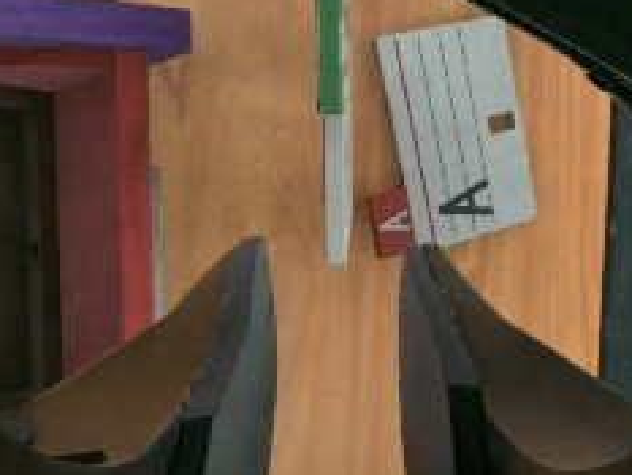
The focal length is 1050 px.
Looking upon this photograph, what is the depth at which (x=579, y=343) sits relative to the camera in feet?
1.513

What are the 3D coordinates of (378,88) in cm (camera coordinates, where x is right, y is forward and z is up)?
(2.5, 41.2, 5.7)

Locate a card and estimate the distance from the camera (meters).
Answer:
(435, 128), 0.419 meters

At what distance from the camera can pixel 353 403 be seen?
410 millimetres

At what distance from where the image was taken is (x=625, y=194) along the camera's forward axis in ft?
1.561

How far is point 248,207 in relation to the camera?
1.275ft

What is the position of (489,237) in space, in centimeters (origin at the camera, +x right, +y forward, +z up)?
(7.3, 43.8, 0.0)

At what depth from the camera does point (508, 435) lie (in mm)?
75

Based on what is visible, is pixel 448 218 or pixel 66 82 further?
pixel 448 218

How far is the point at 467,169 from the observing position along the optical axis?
1.399 feet

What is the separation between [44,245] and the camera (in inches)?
12.37

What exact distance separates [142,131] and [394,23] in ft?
0.595

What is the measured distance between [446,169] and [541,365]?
1.090ft

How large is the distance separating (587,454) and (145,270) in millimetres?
201

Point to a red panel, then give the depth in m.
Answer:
(120, 172), 0.257 m

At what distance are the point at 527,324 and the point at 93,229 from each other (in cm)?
22.9

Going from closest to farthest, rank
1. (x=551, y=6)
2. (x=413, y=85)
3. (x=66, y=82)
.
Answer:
(x=551, y=6)
(x=66, y=82)
(x=413, y=85)

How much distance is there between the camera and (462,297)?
117 mm

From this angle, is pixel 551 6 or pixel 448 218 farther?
pixel 448 218
